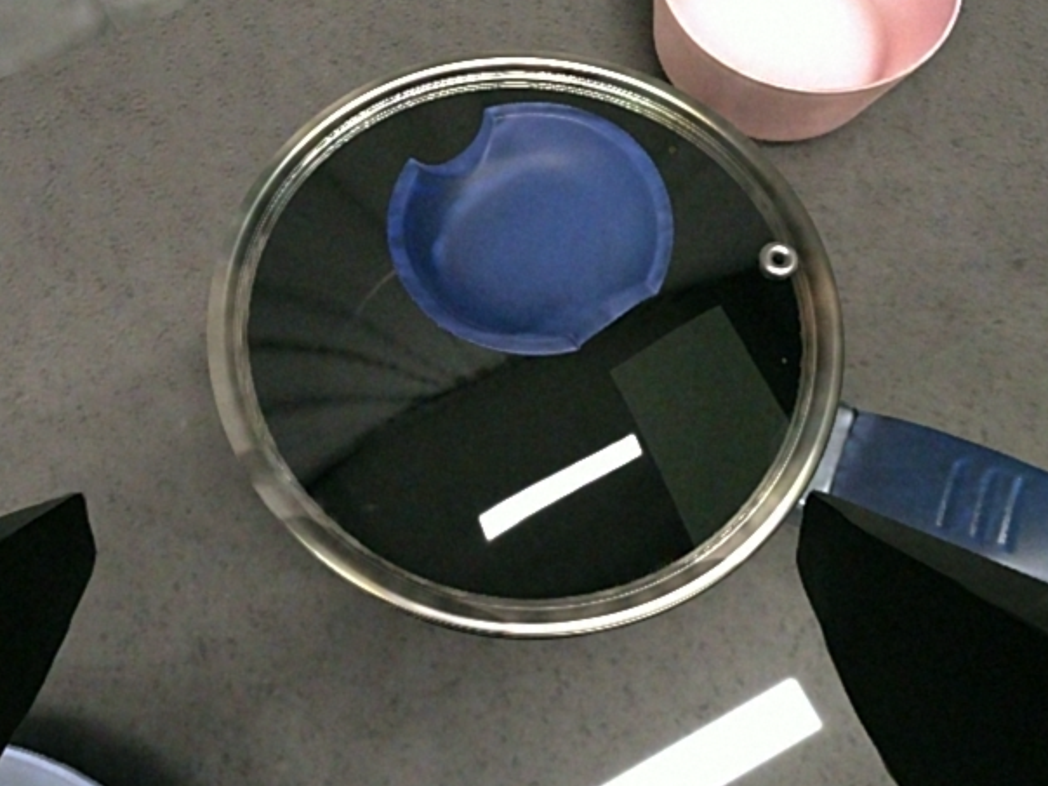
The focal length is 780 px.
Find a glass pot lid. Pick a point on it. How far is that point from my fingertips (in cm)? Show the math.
Where the fingertips would meet: at (449, 538), depth ≈ 9.6 cm
Glass pot lid: at (480, 279), depth ≈ 17.5 cm
Forward = object depth - fingertip depth = 17.5 - 9.6 = 7.9 cm
Right of the fingertips ≈ 0.4 cm
Down from the fingertips ≈ -4.3 cm
Total distance = √(forward² + right² + down²) = √(7.9² + 0.4² + (-4.3)²) = 9.0 cm
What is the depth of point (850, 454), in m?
0.213
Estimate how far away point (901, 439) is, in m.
0.211
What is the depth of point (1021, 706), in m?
0.060
